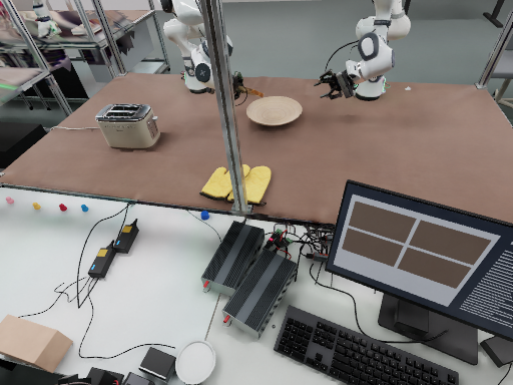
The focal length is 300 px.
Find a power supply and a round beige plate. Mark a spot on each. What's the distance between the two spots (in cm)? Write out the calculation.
Power supply: pixel (270, 279), depth ≈ 90.1 cm
Round beige plate: pixel (272, 110), depth ≈ 166.2 cm
Offset across the image ≈ 72.0 cm
Depth offset = 166.2 − 90.1 = 76.1 cm
Total distance = √(offset across the image² + depth offset²) = √(72.0² + 76.1²) = 104.8 cm
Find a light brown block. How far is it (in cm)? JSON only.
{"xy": [41, 354], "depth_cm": 76.5}
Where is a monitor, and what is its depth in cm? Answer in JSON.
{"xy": [456, 270], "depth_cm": 66.1}
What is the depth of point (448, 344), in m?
0.791
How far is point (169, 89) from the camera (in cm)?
196.4
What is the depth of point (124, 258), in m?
1.060
